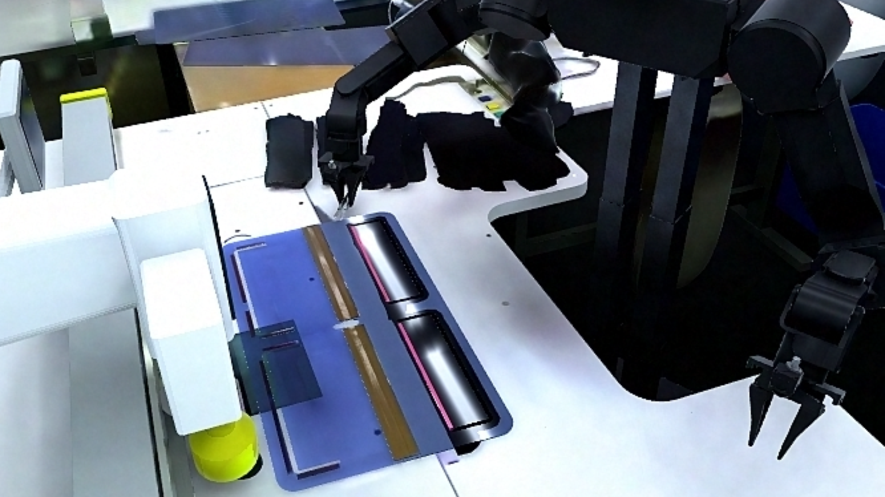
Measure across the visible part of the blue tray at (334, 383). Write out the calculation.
Physical size ~ 35.5 cm
Opposite edges: (249, 370), (455, 319)
Size in the image = sqrt((455 - 249)**2 + (370 - 319)**2) = 212 px
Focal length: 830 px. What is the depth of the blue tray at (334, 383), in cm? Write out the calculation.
Depth = focal length * physical size / size in the image = 830 * 35.5 / 212 = 139.0 cm
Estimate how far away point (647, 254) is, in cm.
148.3
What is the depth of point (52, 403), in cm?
130.1
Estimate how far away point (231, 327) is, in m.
1.21
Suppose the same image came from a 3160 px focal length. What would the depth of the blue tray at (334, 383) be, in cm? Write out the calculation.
Depth = focal length * physical size / size in the image = 3160 * 35.5 / 212 = 529.2 cm
